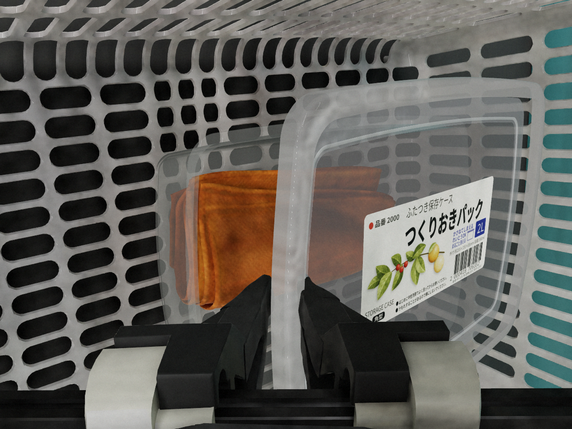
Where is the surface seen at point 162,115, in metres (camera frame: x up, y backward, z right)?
(0.057, -0.313, -0.071)

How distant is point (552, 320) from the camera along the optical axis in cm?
57.3

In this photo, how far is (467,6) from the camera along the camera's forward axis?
30.8 cm

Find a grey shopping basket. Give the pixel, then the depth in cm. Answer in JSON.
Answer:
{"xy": [386, 26], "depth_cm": 33.4}

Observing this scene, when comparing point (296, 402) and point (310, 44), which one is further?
point (310, 44)

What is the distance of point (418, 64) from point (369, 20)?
105 mm

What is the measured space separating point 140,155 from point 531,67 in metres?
0.410

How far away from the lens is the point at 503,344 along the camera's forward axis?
591mm

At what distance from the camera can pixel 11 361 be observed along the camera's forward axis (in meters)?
0.286

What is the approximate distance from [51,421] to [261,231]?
21.3 centimetres

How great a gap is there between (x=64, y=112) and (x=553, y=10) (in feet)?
0.918

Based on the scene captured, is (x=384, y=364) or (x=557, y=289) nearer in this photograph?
(x=384, y=364)

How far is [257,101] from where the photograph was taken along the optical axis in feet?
1.114

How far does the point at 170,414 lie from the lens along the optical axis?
107mm

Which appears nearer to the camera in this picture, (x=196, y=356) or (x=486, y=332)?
(x=196, y=356)

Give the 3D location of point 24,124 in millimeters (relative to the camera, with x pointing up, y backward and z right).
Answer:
(45, -270, -130)

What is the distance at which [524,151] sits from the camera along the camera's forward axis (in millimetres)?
361

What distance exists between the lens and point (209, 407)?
0.356 ft
